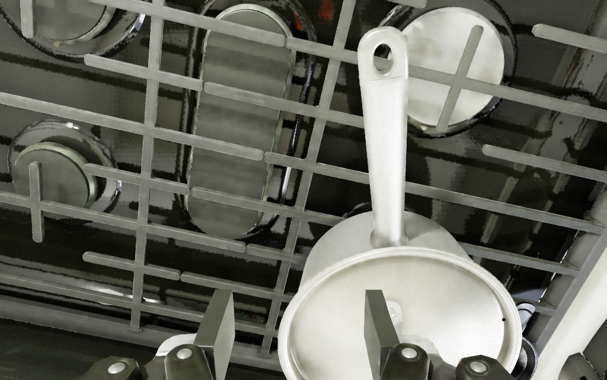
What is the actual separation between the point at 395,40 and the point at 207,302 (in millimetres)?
411

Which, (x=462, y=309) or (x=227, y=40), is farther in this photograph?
(x=227, y=40)

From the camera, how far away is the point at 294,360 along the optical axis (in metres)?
0.380

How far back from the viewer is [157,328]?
19.76 inches

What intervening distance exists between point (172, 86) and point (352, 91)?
179 millimetres

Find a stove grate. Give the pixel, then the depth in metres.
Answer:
[252,352], 0.504 metres

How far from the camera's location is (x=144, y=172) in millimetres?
410

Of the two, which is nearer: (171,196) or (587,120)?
(587,120)

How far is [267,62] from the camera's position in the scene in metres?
0.395

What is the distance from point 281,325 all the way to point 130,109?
267mm

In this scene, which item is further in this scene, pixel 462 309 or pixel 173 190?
pixel 173 190

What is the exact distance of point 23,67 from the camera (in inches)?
17.20

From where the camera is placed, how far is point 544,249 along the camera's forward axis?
0.469 m

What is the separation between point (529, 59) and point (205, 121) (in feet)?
1.022

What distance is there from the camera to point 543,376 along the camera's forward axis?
1.784 feet

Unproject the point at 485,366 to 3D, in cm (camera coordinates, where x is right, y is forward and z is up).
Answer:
(5.2, 12.6, -5.1)

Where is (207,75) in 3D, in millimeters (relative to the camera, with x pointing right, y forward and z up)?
(-88, 403, 104)

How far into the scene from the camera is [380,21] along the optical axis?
406mm
